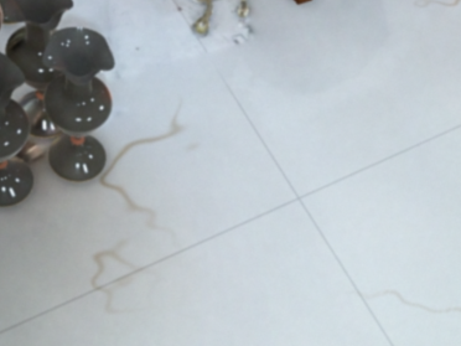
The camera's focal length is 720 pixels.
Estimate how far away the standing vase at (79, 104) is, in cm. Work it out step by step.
Actual span ≈ 8.6 cm
Edge pixels: (43, 104), (112, 104)
Apparent span = 112 − 43 = 69 px
Depth = focal length × actual span ÷ apparent span = 720 × 8.6 ÷ 69 = 89.7 cm
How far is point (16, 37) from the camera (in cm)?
93.1
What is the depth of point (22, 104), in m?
1.056
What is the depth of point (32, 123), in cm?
104.9
